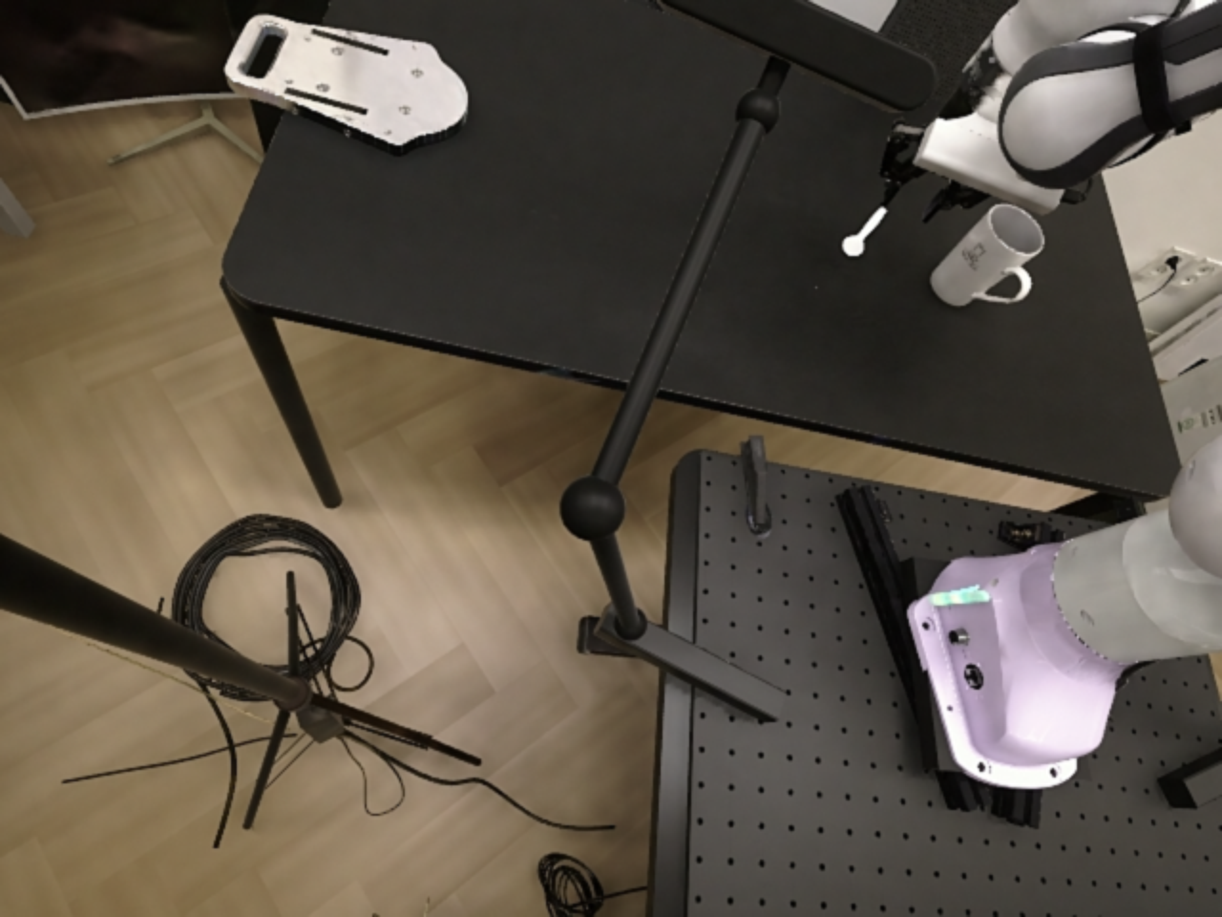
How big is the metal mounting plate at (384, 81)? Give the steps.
Physical size ≈ 29.3 cm
Opposite edges: (241, 32), (465, 121)
Size in the image = √((465 − 241)² + (121 − 32)²) = 241 px
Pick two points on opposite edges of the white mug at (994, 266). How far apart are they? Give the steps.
Physical size ≈ 11.1 cm
Opposite edges: (965, 237), (1024, 295)
Size in the image = √((1024 − 965)² + (295 − 237)²) = 83 px
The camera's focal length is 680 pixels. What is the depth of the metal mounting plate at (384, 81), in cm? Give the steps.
Depth = focal length × physical size ÷ size in the image = 680 × 29.3 ÷ 241 = 82.7 cm
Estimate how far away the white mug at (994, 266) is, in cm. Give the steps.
Depth = focal length × physical size ÷ size in the image = 680 × 11.1 ÷ 83 = 90.9 cm
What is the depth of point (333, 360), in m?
1.536
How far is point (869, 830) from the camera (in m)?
0.650
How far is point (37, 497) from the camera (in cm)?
128.7
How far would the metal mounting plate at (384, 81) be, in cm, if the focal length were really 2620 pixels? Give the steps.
Depth = focal length × physical size ÷ size in the image = 2620 × 29.3 ÷ 241 = 318.5 cm
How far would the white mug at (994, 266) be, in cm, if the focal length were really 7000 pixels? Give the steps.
Depth = focal length × physical size ÷ size in the image = 7000 × 11.1 ÷ 83 = 936.1 cm
